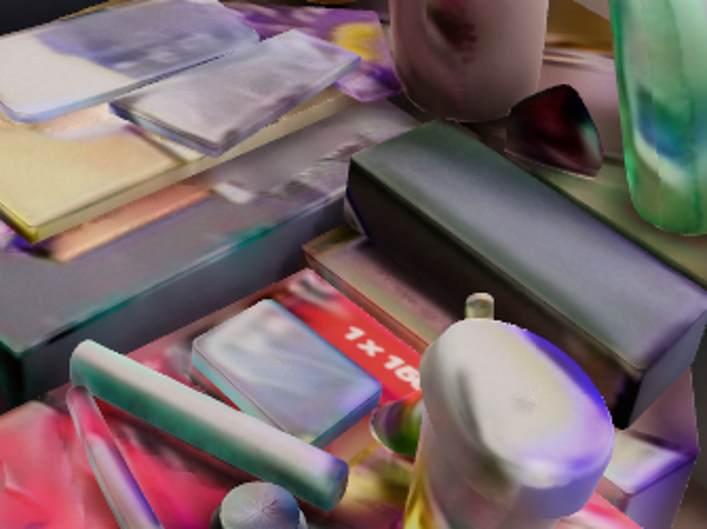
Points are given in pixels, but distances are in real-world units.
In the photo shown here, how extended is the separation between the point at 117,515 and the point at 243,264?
0.508ft

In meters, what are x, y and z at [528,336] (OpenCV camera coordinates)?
(0.061, 0.025, 0.539)

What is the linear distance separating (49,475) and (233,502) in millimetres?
78

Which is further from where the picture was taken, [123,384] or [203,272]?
[203,272]

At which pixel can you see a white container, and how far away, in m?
(501, 416), 0.517 m

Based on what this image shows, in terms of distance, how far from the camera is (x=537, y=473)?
50.3 centimetres

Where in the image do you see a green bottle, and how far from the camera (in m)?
(689, 30), 0.632 m

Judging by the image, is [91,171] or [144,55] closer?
[91,171]

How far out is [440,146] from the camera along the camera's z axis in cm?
69.6

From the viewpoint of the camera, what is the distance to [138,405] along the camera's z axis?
0.594m

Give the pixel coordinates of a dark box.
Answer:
[473, 207]

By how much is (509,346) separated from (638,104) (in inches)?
6.76

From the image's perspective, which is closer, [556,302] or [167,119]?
[556,302]

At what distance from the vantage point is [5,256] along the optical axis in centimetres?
63.9

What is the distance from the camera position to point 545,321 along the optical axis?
0.627 metres

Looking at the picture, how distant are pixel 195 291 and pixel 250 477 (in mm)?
103

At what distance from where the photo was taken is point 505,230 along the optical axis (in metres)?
0.655

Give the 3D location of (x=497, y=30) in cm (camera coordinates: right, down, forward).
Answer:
(6.5, -10.5, 70.0)

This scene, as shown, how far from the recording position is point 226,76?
720mm

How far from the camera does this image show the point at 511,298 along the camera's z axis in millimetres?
637
